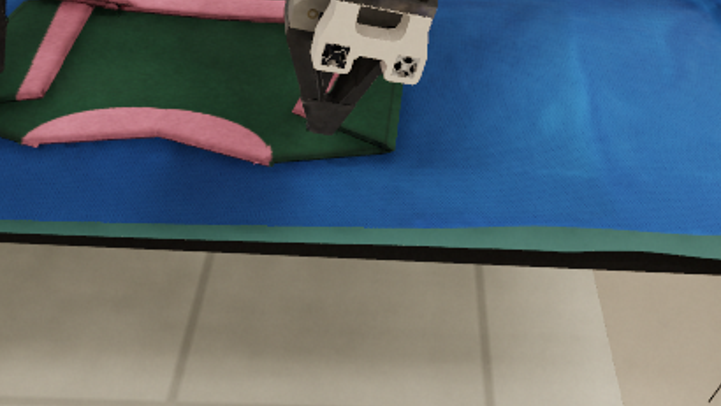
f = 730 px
From the look of it, the point at [317, 382] is 118cm from the camera.
The distance between the lens and the point at [554, 304] is 130cm.
The point at [521, 261] and the point at [463, 350] sit about 85cm from each other.
For the point at [521, 261] versus the point at [48, 378], closer to the camera is the point at [521, 261].
From the point at [554, 304] to the point at [317, 382] it is 45cm.
